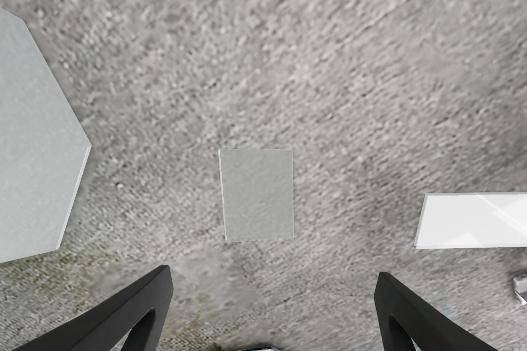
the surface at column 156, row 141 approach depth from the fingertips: 0.044 metres
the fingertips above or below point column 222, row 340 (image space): Above
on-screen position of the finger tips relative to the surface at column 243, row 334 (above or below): Above
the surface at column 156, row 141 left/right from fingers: Left: 0.057 metres
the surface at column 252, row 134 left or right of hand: Left
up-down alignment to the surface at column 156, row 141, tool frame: Up: 0.043 metres
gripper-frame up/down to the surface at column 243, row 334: Down: 0.093 metres
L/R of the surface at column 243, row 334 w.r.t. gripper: Left
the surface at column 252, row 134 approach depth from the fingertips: 0.045 metres
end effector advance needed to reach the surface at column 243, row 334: 0.042 metres
